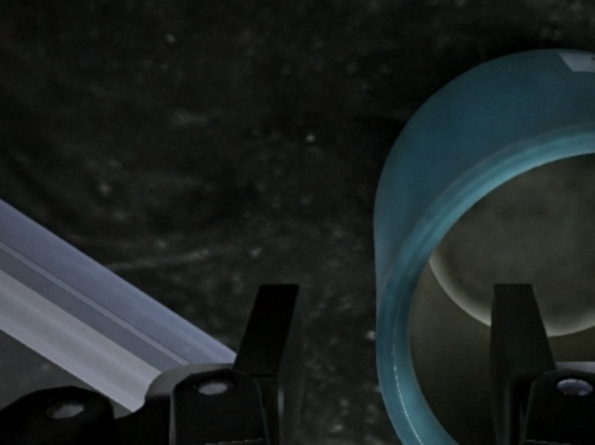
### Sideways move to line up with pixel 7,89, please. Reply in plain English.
For the fingers to line up with pixel 7,89, the hand should shift 97 mm to the left.

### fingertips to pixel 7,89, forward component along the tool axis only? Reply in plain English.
Pixel 7,89 lies ahead of the gripper tips, along the gripper axis, by 80 mm.

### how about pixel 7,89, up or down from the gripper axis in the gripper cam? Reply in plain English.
To line up on pixel 7,89, the camera view shows the gripper should go up.

